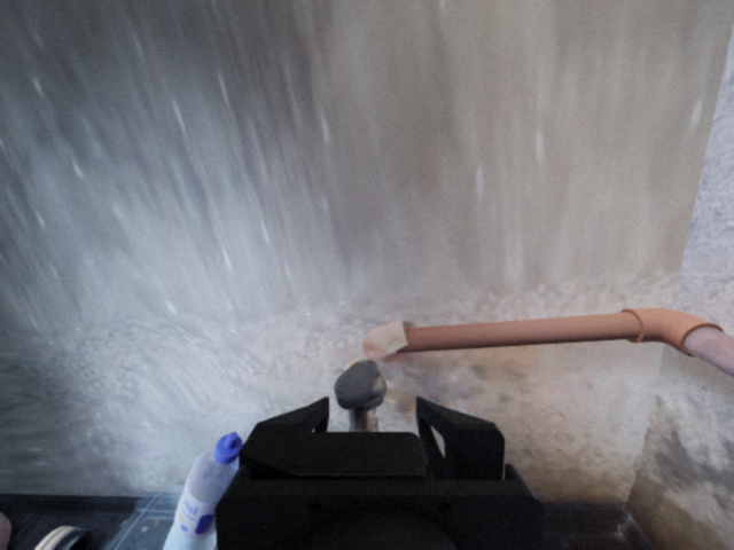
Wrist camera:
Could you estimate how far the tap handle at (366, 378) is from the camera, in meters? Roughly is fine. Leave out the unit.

0.19

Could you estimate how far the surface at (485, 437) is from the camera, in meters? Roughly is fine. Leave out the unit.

0.11

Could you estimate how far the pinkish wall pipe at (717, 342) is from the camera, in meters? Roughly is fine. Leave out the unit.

0.21

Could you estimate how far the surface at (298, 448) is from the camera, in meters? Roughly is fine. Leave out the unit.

0.11

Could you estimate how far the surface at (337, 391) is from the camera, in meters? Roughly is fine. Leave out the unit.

0.19

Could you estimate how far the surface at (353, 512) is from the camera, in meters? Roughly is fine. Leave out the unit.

0.08

